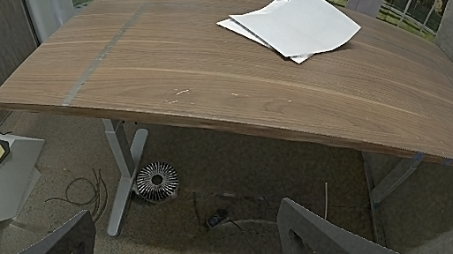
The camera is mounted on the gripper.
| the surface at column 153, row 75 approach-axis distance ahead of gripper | 35.4 centimeters |
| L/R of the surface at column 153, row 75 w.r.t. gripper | left |
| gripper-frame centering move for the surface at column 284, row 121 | 15.1 centimeters to the right and 5.9 centimeters down |
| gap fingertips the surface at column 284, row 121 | 29.3 centimeters |
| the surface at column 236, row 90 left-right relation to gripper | right |
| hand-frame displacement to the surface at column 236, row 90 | 8.7 centimeters to the right, 3.3 centimeters down and 31.0 centimeters forward |
